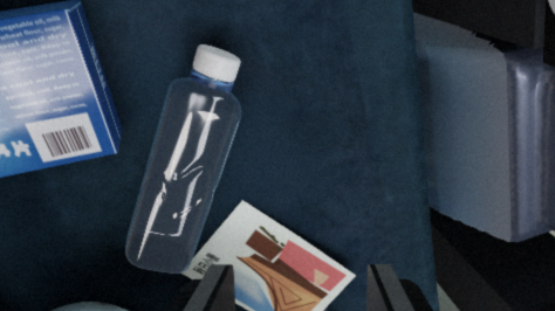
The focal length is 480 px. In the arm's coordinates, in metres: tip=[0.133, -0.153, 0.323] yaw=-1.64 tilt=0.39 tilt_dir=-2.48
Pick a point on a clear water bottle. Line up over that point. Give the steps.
Clear water bottle: at (198, 98)
Where the gripper would land: (221, 94)
Gap right in the picture ≈ -0.017 m
Gap up in the picture ≈ 0.002 m
Picture right, in the arm's axes = (cos(yaw), sin(yaw)) = (cos(-1.64), sin(-1.64)) = (-0.069, -0.998)
Picture up, in the arm's axes = (-sin(yaw), cos(yaw)) = (0.998, -0.069)
Move = gap right * picture right + gap up * picture up = -0.017 * (-0.069, -0.998) + 0.002 * (0.998, -0.069) = (0.003, 0.017) m
Target = tip + move = (0.133, -0.153) + (0.003, 0.017) = (0.136, -0.136) m
Length of the move = sqrt(0.003^2 + 0.017^2) = 0.017 m
Lined up before moving (within 0.02 m)? 0.017 < 0.02, so yes
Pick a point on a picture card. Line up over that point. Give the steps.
Picture card: at (283, 291)
Where the gripper would land: (221, 94)
Gap right in the picture ≈ 0.046 m
Gap up in the picture ≈ -0.216 m
Picture right, in the arm's axes = (cos(yaw), sin(yaw)) = (cos(-1.64), sin(-1.64)) = (-0.069, -0.998)
Picture up, in the arm's axes = (-sin(yaw), cos(yaw)) = (0.998, -0.069)
Move = gap right * picture right + gap up * picture up = 0.046 * (-0.069, -0.998) + (-0.216) * (0.998, -0.069) = (-0.219, -0.031) m
Target = tip + move = (0.133, -0.153) + (-0.219, -0.031) = (-0.086, -0.184) m
Length of the move = sqrt((-0.219)^2 + (-0.031)^2) = 0.221 m
Lined up before moving (within 0.02 m)? 0.221 >= 0.02, so no
